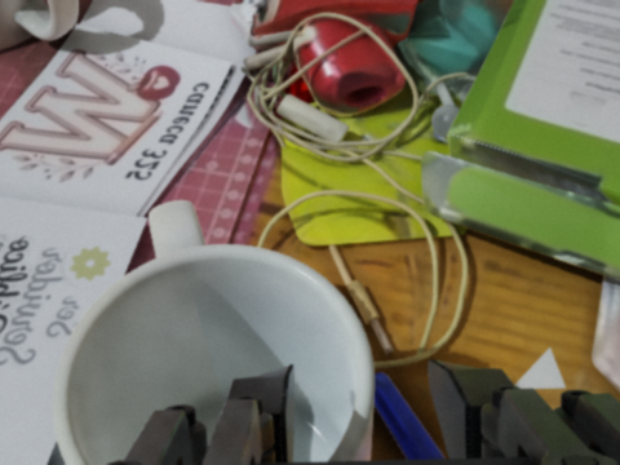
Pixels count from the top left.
Prompt: I want to know how far pixel 557,35 is from the camera. Measure in millimeters.
Response: about 355 mm

Prompt: How far back from the lens is the red rounded holder at 345,78 in millimeters?
Response: about 380 mm

Prompt: Would you say the white paper sheet at 191,18 is behind pixel 563,308, depth-wise, from the camera's view? Reply YES or NO.
Response: YES

Prompt: Depth of the off-white cord at 287,107 from the viewer in millimeters?
Response: about 385 mm

Prompt: Which is at a greater distance from the camera, pixel 500,20 or pixel 444,421?
Response: pixel 500,20

Prompt: Looking at this photo, what's the depth of pixel 69,198 in millimeters?
Response: about 374 mm

Prompt: What is the distance between the camera and pixel 270,252 in millimeters?
Response: about 243 mm

